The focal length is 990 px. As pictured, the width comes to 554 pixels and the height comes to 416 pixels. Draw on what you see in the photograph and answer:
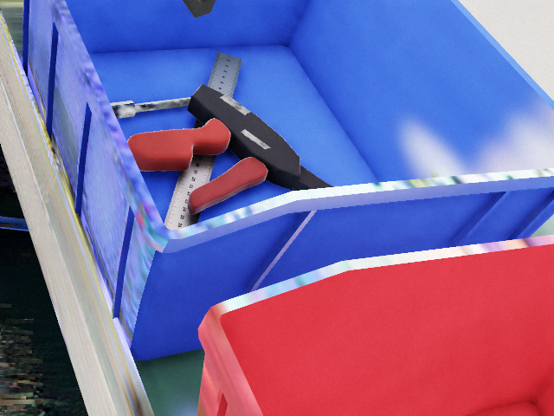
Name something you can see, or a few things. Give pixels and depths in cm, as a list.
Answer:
- silver rod (119,107): 90.8 cm

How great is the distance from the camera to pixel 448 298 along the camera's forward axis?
2.131 ft

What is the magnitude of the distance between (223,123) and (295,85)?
14.9 cm

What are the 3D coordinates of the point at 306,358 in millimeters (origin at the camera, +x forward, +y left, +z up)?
(627, -19, -95)

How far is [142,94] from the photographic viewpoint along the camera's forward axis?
952 millimetres

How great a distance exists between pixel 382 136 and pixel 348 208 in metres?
0.283

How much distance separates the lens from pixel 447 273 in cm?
63.3

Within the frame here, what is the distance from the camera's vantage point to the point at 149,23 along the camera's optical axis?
995 mm

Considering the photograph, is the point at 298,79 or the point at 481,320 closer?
the point at 481,320

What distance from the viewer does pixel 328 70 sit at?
3.325 ft

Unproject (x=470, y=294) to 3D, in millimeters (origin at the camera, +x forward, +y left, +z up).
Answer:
(656, -128, -57)

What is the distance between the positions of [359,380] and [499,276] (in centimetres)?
11.6

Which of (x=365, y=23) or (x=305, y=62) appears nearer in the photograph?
(x=365, y=23)

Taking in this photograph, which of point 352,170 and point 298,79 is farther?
point 298,79

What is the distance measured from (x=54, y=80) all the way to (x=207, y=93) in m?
0.155

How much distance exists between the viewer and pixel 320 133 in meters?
0.969

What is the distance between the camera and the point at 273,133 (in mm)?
912

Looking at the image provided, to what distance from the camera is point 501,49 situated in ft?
2.738
